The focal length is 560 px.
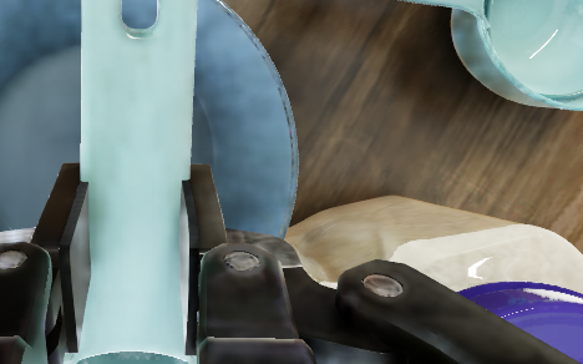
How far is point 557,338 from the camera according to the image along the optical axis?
0.16 metres

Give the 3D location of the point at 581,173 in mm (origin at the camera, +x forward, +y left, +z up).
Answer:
(343, -147, 6)

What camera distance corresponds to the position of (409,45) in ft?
1.04

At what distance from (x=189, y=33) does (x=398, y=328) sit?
0.06 meters

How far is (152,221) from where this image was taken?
0.11m

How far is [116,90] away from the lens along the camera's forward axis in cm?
10.2

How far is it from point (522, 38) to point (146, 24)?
192mm

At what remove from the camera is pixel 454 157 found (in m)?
0.33

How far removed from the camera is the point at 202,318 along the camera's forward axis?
7.1cm

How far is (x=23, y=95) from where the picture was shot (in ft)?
0.88

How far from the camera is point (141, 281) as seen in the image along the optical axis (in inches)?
4.62

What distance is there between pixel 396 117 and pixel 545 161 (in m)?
0.08

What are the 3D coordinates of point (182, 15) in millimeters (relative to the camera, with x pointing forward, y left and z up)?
(101, 20, 31)

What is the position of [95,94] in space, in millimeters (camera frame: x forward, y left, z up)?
(101, 38, 17)

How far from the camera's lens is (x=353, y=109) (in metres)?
0.31

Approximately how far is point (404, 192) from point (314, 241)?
70 millimetres

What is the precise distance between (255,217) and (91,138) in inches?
5.99
